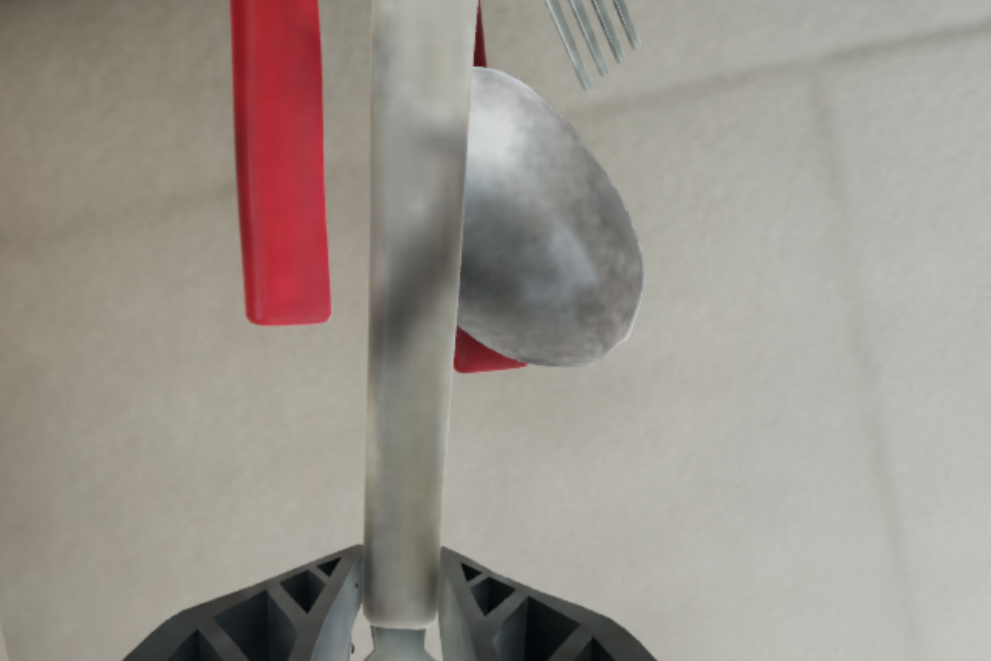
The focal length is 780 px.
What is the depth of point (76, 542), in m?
0.28
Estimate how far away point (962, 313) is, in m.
0.26
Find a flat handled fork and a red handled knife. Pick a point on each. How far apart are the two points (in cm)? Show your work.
Flat handled fork: pixel (408, 387), depth ~ 10.1 cm
Red handled knife: pixel (260, 84), depth ~ 13.5 cm
Gap in the image plane ~ 5.9 cm
Depth gap = 13.5 - 10.1 = 3.4 cm
Straight-line distance = sqrt(gap in the image plane**2 + depth gap**2) = sqrt(5.9**2 + 3.4**2) = 6.8 cm
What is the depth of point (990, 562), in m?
0.27
